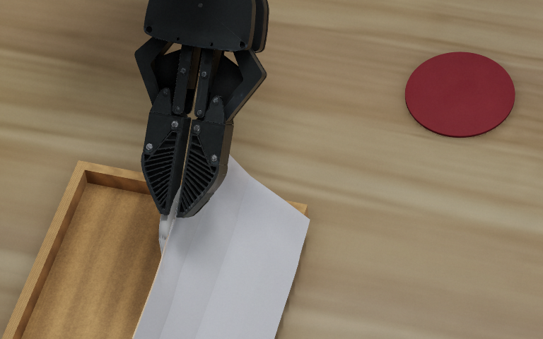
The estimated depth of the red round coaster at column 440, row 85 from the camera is 1.7 m.
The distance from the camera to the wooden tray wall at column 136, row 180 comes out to 1.7 m.
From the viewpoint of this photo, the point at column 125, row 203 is 1.7 m away.
